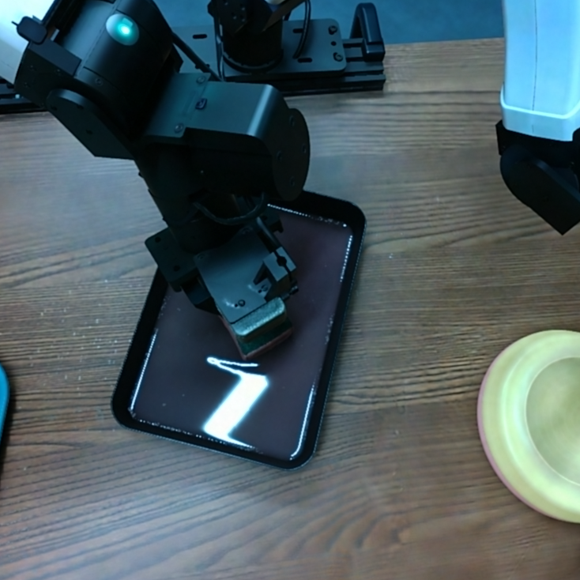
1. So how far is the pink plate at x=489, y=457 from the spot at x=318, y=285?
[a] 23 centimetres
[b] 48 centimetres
[a]
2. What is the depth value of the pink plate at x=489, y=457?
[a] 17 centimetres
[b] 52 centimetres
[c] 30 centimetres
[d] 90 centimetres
[b]
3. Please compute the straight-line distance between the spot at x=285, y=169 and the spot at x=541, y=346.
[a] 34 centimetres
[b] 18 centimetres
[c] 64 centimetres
[a]
